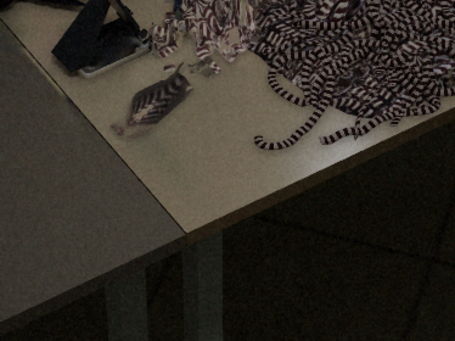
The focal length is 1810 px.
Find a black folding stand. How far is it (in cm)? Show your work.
Pixel: (90, 37)
Opposite edges: (65, 67), (126, 6)
Apparent size = sqrt((126 - 65)**2 + (67 - 6)**2) = 86 px
Actual size ~ 12.1 cm
Depth = focal length * actual size / apparent size = 1810 * 12.1 / 86 = 254.7 cm
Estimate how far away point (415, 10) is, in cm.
254.7
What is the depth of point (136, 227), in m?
2.323
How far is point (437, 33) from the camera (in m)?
2.547
